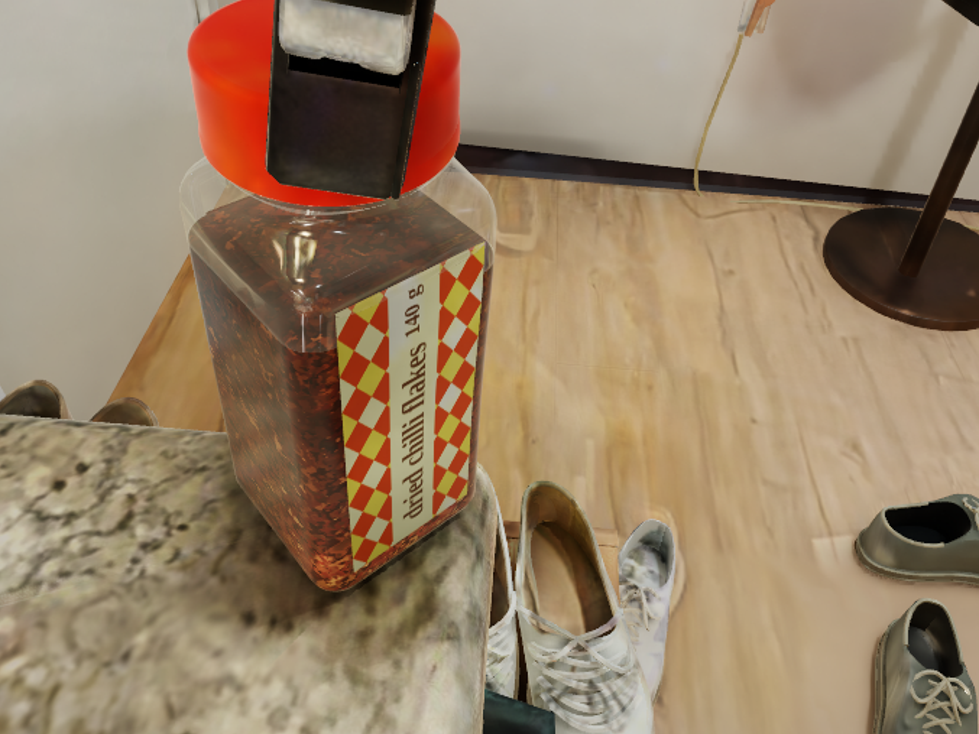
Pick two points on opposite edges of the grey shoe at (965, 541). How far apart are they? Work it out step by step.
Physical size ~ 12.2 cm
Edges: (962, 583), (969, 494)
Size in the image = sqrt((969 - 962)**2 + (583 - 494)**2) = 89 px
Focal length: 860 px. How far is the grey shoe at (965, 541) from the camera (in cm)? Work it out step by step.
Distance from the camera = focal length * physical size / size in the image = 860 * 12.2 / 89 = 117.9 cm
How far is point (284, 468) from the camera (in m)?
0.213
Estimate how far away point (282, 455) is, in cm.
21.0
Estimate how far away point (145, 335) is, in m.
1.488
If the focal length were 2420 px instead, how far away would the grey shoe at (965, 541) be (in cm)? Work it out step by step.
Distance from the camera = focal length * physical size / size in the image = 2420 * 12.2 / 89 = 331.7 cm
